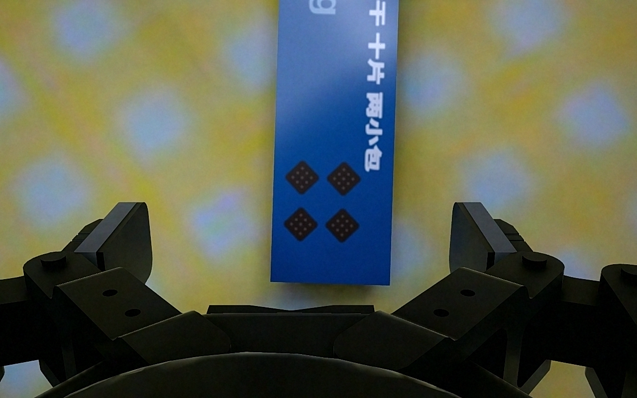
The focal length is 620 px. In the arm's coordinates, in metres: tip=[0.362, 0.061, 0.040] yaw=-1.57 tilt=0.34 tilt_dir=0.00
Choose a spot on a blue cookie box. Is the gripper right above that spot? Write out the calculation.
Blue cookie box: pixel (312, 134)
Going straight down, the gripper lands at: (305, 219)
Error right in the image ≈ 0.002 m
Error up in the image ≈ 0.033 m
Image right, in the arm's axes = (cos(yaw), sin(yaw)) = (cos(-1.57), sin(-1.57)) = (0.001, -1.000)
Image up, in the arm's axes = (-sin(yaw), cos(yaw)) = (1.000, 0.001)
Move = error right × image right + error up × image up = 0.002 × (0.001, -1.000) + 0.033 × (1.000, 0.001) = (0.033, -0.002) m
Goal = tip + move = (0.362, 0.061) + (0.033, -0.002) = (0.395, 0.059) m
Length of the move = √(0.033² + (-0.002)²) = 0.033 m
Lined up (within 0.02 m)? 0.033 ≥ 0.02, so no
